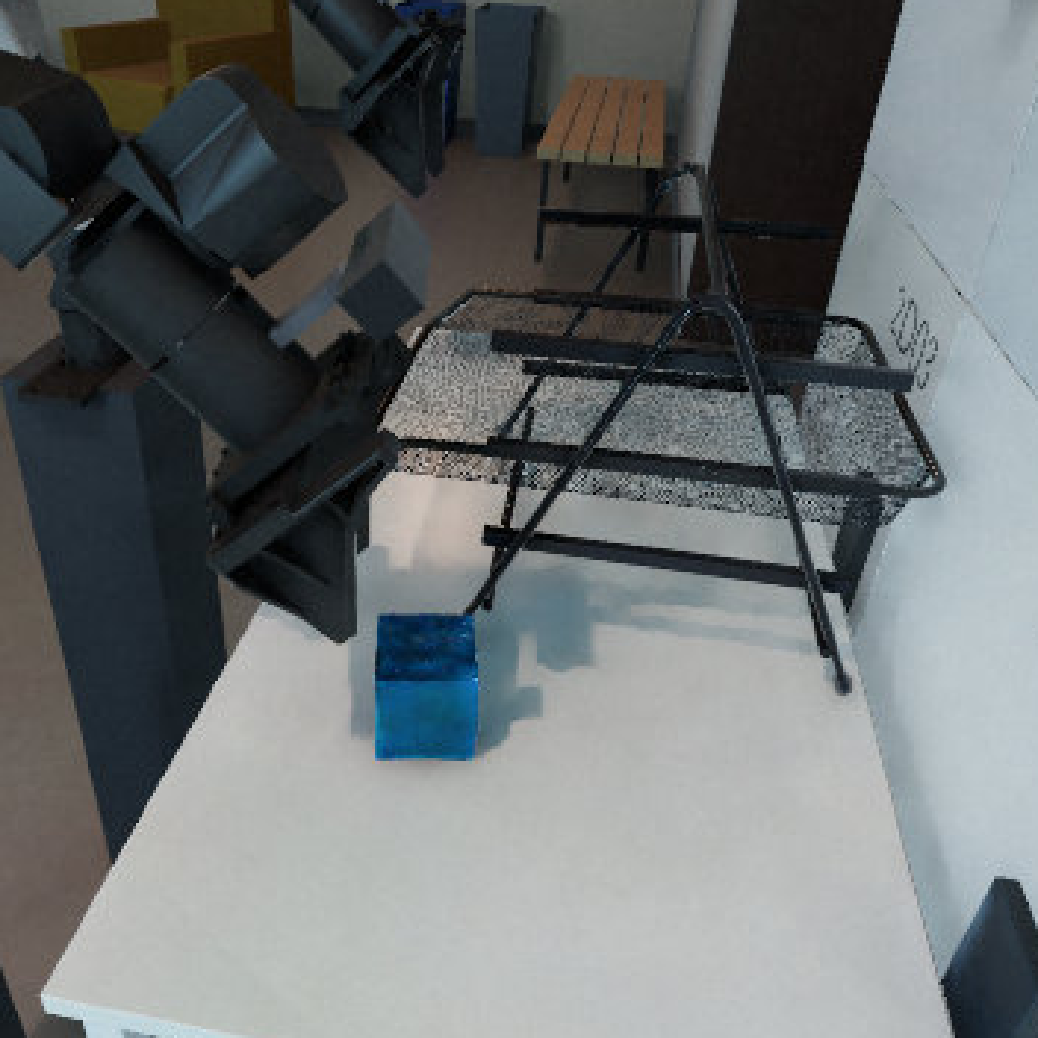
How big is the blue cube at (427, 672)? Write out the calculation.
Physical size ≈ 8.0 cm
Edge pixels: (427, 614), (427, 757)
Size in the image = 757 - 614 = 143 px
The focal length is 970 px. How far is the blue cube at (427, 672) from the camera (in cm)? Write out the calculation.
Depth = focal length * physical size / size in the image = 970 * 8.0 / 143 = 54.3 cm
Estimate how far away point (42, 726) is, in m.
1.59
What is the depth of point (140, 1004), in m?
0.43
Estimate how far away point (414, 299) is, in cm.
38.2
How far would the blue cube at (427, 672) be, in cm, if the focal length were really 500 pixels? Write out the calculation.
Depth = focal length * physical size / size in the image = 500 * 8.0 / 143 = 28.0 cm
